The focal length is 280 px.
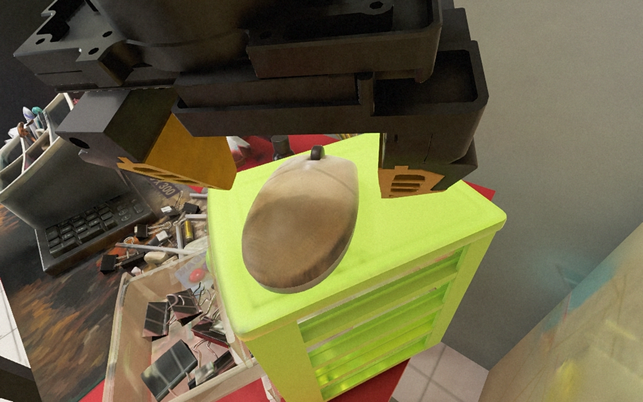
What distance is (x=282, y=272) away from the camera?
0.418 feet

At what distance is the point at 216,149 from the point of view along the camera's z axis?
0.469 ft

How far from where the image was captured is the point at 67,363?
328 mm

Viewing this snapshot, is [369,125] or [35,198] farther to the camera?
[35,198]

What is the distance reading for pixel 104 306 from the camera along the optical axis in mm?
379

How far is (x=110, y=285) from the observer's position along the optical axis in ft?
1.32

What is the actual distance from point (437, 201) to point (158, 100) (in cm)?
16.5

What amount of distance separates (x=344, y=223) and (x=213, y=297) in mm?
174

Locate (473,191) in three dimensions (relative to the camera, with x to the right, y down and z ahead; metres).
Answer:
(0.103, -0.007, 0.188)

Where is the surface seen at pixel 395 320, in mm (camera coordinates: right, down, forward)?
(61, 97, 227)

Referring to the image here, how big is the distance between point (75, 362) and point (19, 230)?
34.8cm

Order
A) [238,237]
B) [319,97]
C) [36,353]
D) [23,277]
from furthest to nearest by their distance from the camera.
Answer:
[23,277] > [36,353] > [238,237] > [319,97]

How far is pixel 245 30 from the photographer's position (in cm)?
5.4

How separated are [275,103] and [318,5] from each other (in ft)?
0.08

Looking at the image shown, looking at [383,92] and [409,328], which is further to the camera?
[409,328]

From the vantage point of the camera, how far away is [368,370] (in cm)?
28.8

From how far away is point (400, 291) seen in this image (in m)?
0.19
